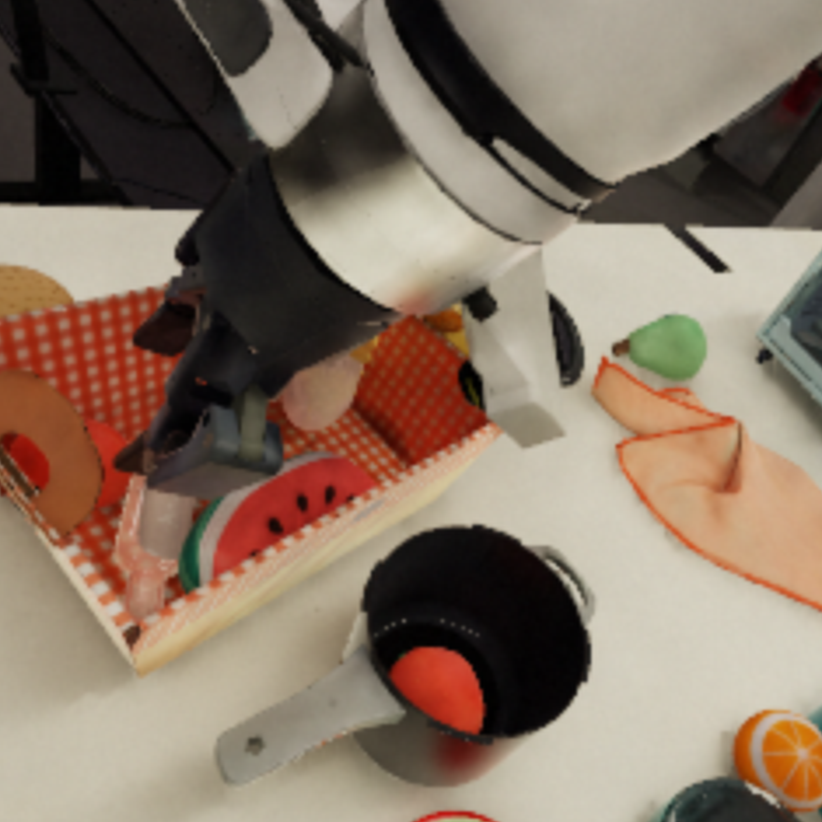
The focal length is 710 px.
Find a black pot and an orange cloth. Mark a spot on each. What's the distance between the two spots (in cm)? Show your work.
Black pot: at (484, 606), depth ≈ 43.1 cm
Orange cloth: at (694, 487), depth ≈ 59.6 cm
Offset in the image plane ≈ 18.2 cm
Depth offset = 59.6 - 43.1 = 16.5 cm
Total distance = √(offset in the image plane² + depth offset²) = √(18.2² + 16.5²) = 24.6 cm
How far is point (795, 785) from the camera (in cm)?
41.7
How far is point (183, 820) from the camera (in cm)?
31.9
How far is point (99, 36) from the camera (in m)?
0.87
